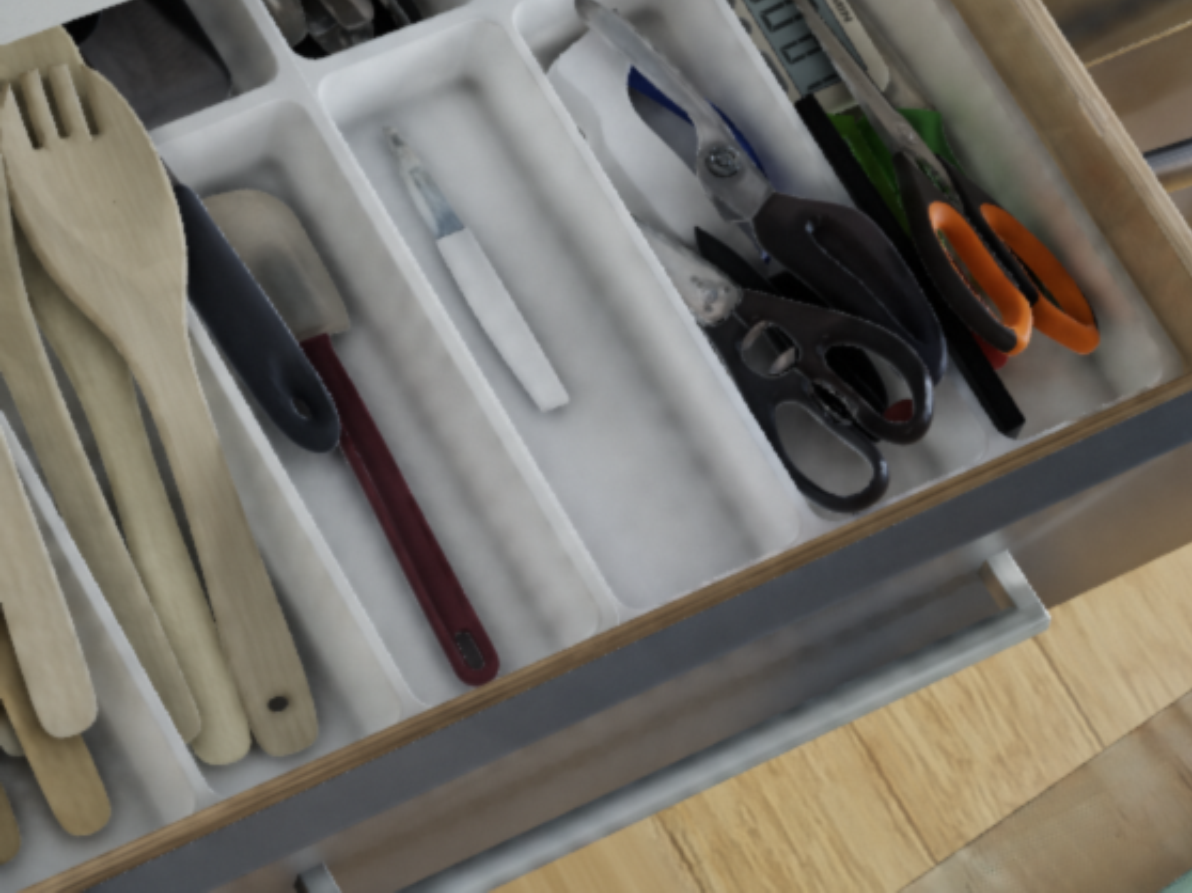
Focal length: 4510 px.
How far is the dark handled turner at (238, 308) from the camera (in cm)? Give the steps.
True size: about 2.7 cm
Edge pixels: (209, 329), (264, 292)
Size in pixels = sqrt((264 - 209)^2 + (329 - 292)^2) = 66 px
Depth = focal length * true size / size in pixels = 4510 * 2.7 / 66 = 184.5 cm
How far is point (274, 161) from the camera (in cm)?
188.2
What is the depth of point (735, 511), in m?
1.861
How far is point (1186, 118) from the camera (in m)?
2.496
